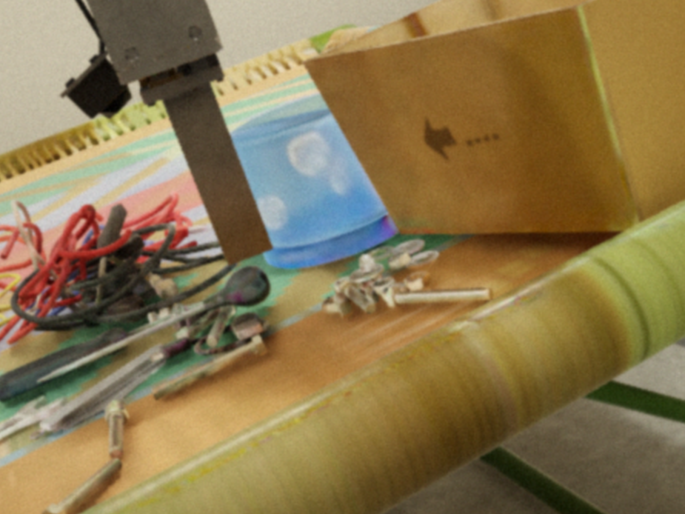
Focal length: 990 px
The camera is separated from the black cable coil @ (116, 307) by 569 millimetres.
From the viewpoint of this photo, the silver open-ended wrench @ (37, 405) is 494 millimetres away.
The range from the camera to the brown cardboard box @ (530, 131) is 424 millimetres.
The dark rounded knob @ (250, 290) lies at roughly 505 millimetres from the camera.
Between pixel (22, 505) and pixel (471, 496), the nearer to the camera turns out to be pixel (22, 505).
The silver open-ended wrench @ (37, 405) and the brown cardboard box @ (530, 131) sit about 272 millimetres from each other.
